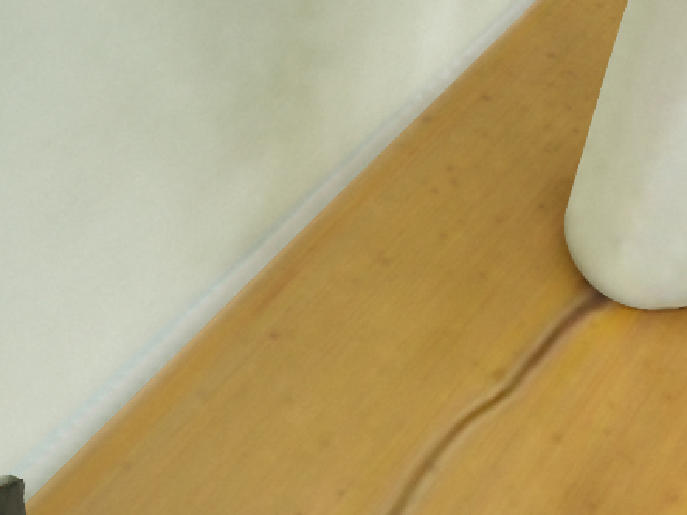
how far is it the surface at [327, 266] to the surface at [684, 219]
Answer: 150 millimetres or so.
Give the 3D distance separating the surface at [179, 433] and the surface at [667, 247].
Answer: My estimate is 205 millimetres.
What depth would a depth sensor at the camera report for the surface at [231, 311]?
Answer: Depth: 402 millimetres.
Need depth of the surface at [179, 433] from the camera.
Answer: I'd say 372 millimetres.
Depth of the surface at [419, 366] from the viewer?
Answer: Somewhere near 388 millimetres.
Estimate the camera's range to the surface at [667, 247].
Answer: The surface at [667, 247] sits about 365 millimetres away.
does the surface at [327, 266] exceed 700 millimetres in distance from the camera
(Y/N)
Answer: N.
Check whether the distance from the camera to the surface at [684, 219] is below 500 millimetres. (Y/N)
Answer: Y.
